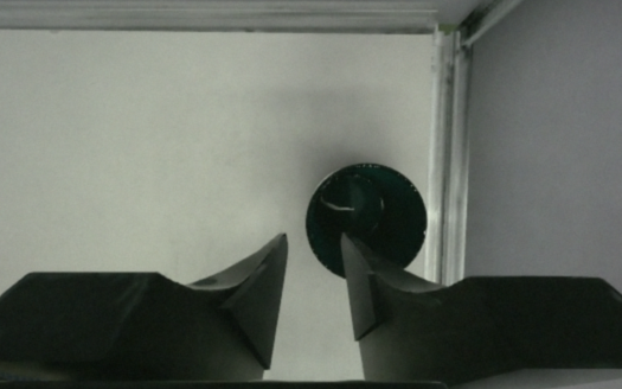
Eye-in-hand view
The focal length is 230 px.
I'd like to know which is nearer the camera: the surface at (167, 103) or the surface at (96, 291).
the surface at (96, 291)
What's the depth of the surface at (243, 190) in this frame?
253 millimeters
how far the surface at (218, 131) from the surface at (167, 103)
61 millimeters
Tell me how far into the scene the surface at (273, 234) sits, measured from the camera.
257 millimeters
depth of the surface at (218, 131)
247 millimeters
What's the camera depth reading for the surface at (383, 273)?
80 millimeters
